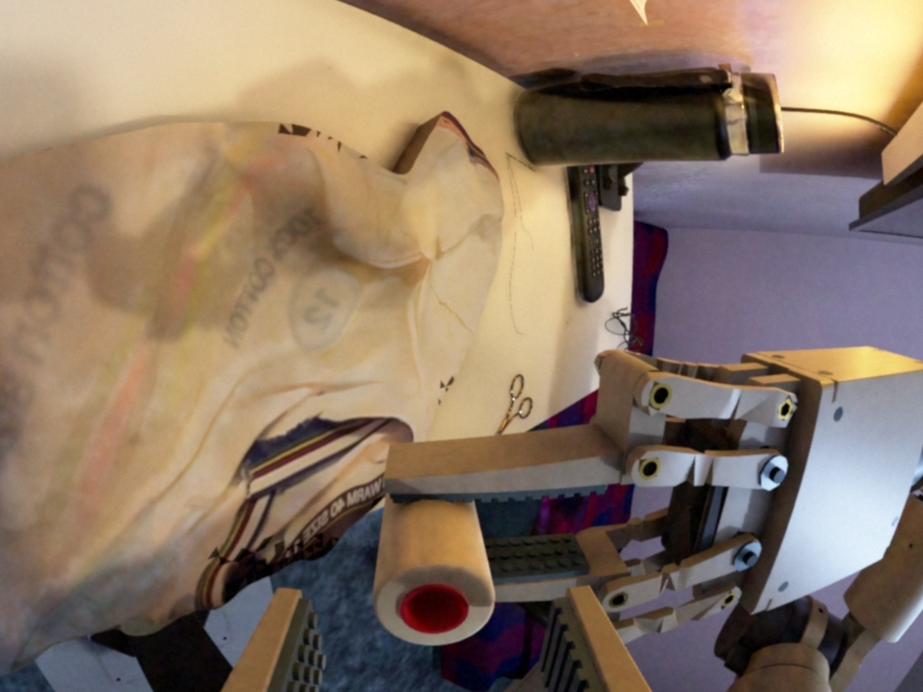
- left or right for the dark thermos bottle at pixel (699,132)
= right
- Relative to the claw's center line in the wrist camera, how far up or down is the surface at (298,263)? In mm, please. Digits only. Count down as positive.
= -61
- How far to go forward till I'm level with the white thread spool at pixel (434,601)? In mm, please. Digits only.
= 19
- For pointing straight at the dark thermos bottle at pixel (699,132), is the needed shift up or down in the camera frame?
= up
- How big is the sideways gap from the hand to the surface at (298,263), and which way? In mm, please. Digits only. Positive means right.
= -76
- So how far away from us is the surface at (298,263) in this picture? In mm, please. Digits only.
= 258
